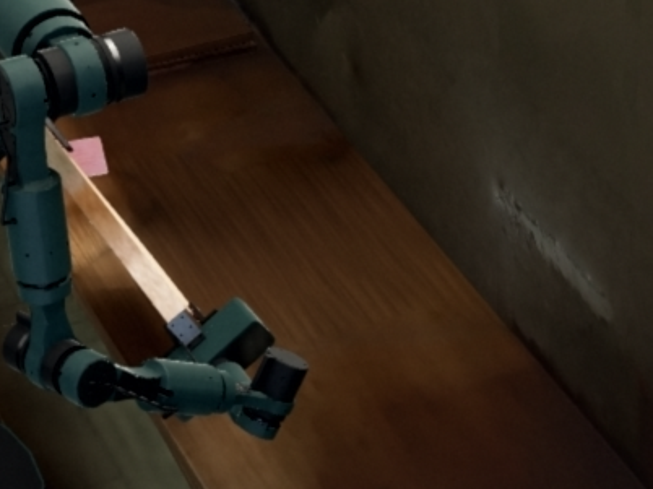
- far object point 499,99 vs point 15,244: point 499,99
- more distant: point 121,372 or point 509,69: point 509,69
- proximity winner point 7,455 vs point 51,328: point 51,328
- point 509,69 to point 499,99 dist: 0.07 m
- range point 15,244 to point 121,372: 0.19 m
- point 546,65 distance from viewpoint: 3.00 m
